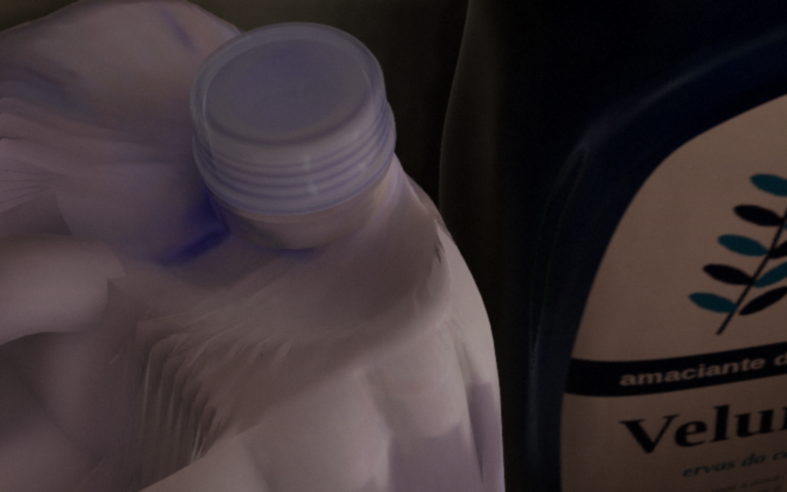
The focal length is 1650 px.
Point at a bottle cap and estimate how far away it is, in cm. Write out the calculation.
Location: (299, 85)
Endpoints: (192, 138), (387, 99)
Size in the image = sqrt((387 - 192)**2 + (138 - 99)**2) = 199 px
Real size ~ 4.6 cm
Distance from the camera = focal length * real size / size in the image = 1650 * 4.6 / 199 = 38.1 cm
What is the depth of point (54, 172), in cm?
39.8
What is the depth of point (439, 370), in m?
0.35
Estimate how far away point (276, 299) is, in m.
0.37
